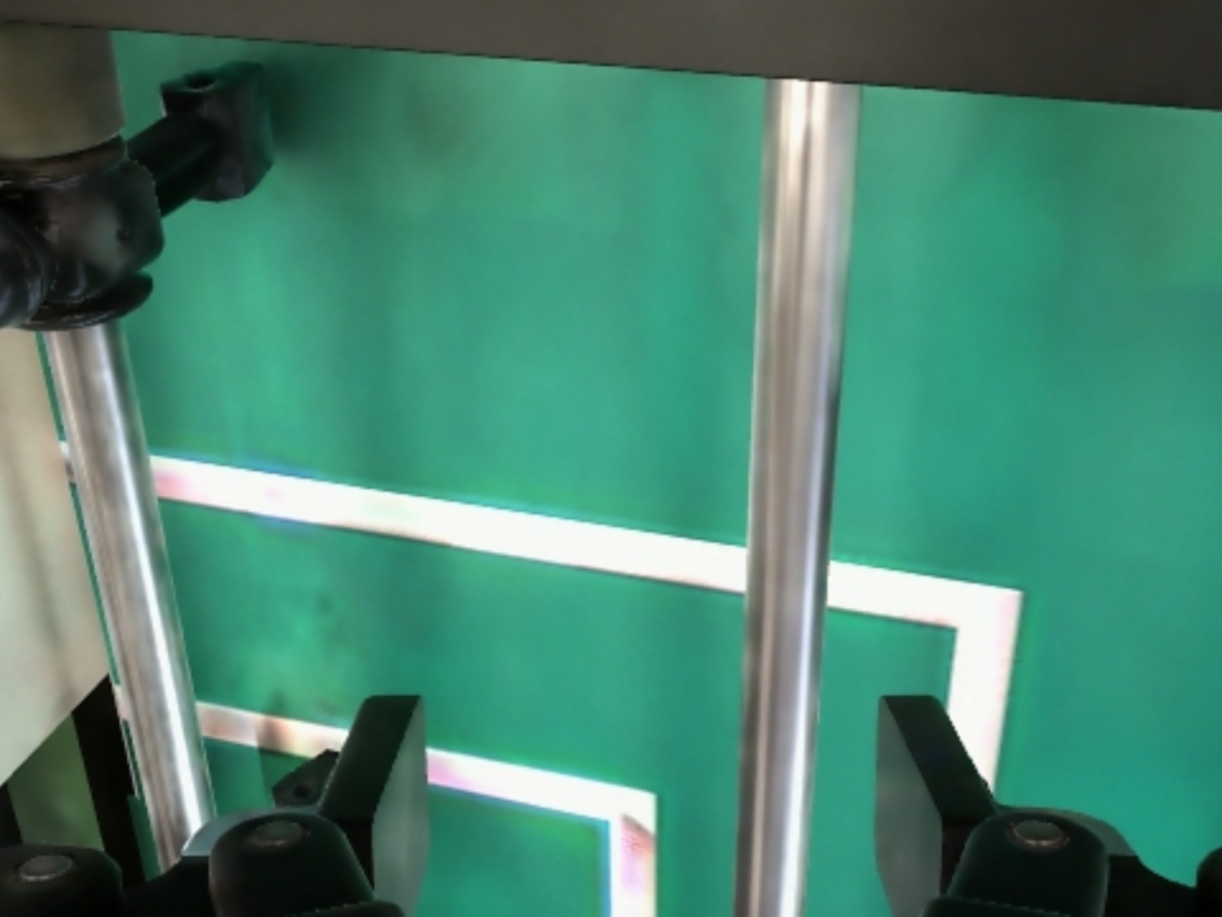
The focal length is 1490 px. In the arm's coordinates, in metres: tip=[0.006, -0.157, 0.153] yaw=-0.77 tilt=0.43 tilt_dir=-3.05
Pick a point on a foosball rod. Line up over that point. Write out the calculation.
Foosball rod: at (52, 123)
Where the gripper would land: (797, 412)
Error right in the image: about -0.138 m
Error up in the image: about 0.039 m
Image right, in the arm's axes = (cos(yaw), sin(yaw)) = (cos(-0.77), sin(-0.77)) = (0.718, -0.696)
Image up, in the arm's axes = (-sin(yaw), cos(yaw)) = (0.696, 0.718)
Move = error right * image right + error up * image up = -0.138 * (0.718, -0.696) + 0.039 * (0.696, 0.718) = (-0.072, 0.124) m
Goal = tip + move = (0.006, -0.157) + (-0.072, 0.124) = (-0.066, -0.033) m
Distance to move = sqrt((-0.072)^2 + 0.124^2) = 0.143 m
Already lined up (within 0.02 m)? 0.143 >= 0.02, so no
